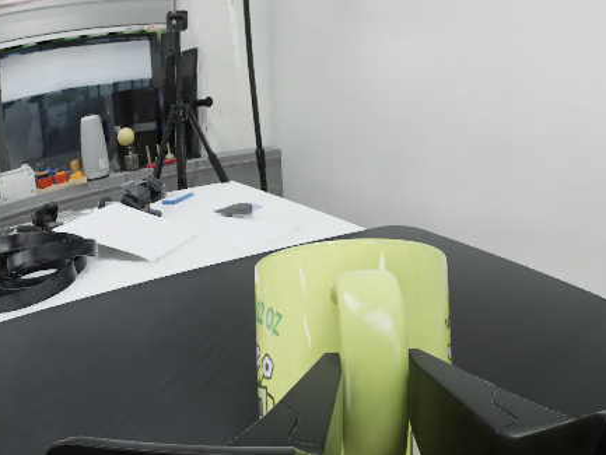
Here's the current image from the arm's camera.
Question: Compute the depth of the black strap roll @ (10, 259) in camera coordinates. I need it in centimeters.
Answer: 54.6

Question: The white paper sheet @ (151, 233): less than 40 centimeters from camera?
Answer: No

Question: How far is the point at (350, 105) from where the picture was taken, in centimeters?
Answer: 165.1

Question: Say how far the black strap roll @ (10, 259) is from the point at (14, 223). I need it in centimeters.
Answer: 98.1

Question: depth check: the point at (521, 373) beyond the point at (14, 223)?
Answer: No

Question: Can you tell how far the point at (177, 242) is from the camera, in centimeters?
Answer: 73.2

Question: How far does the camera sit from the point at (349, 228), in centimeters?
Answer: 76.8

